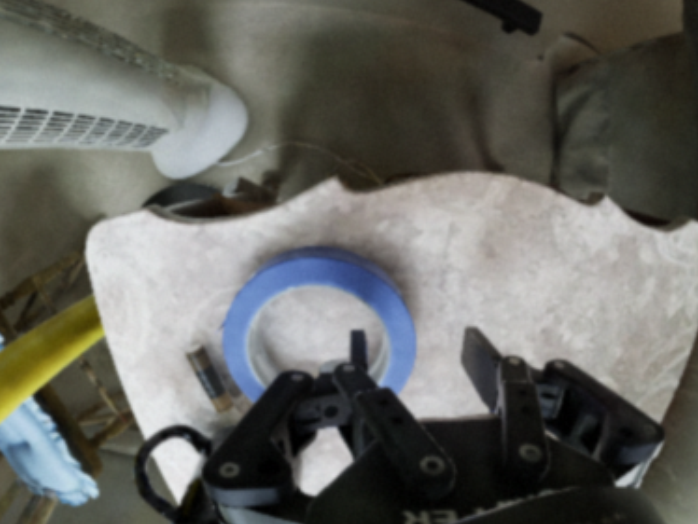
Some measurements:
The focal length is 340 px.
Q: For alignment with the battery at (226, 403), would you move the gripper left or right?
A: left
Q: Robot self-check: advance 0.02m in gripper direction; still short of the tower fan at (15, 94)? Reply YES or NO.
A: YES
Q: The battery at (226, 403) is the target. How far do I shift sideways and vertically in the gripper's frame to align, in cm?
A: left: 11cm / down: 6cm
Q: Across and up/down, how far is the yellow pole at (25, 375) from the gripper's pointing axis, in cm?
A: left: 37cm / down: 8cm
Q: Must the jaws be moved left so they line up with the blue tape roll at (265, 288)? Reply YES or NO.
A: YES
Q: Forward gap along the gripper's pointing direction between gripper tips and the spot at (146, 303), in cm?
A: around 3cm
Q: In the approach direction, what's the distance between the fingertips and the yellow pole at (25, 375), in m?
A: around 0.04m
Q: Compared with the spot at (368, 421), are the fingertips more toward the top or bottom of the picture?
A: top
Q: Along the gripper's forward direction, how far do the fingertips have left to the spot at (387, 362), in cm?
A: around 1cm
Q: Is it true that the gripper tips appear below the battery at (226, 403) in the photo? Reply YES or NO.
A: NO
